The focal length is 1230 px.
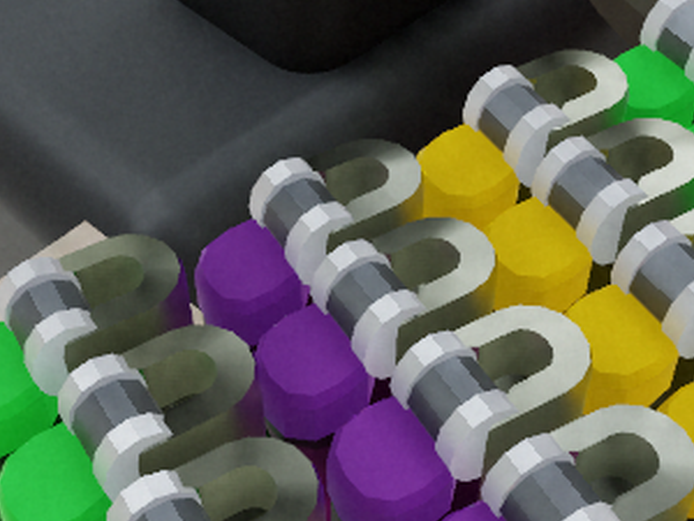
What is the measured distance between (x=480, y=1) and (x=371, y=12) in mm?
82

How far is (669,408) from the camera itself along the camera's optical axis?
0.100 m

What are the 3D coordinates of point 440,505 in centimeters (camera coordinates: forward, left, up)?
(9.8, -0.7, -1.9)

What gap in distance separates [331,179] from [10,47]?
0.620 metres

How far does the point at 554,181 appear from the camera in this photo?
0.371 feet

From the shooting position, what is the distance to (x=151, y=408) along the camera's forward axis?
96mm

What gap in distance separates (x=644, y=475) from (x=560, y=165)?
0.031 meters

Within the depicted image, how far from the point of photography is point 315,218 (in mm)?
108

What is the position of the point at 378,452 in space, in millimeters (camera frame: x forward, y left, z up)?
(98, -2, -15)

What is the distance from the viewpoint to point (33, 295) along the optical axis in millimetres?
103

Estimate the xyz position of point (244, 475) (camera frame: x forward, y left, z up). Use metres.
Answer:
(0.093, 0.008, -0.016)

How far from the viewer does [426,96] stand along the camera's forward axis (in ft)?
2.252

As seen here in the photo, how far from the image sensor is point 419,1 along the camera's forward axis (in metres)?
0.698

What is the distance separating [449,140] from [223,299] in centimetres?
2.8

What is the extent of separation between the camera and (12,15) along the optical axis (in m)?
0.715

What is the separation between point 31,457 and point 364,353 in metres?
0.028

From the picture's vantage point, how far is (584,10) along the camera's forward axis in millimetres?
750
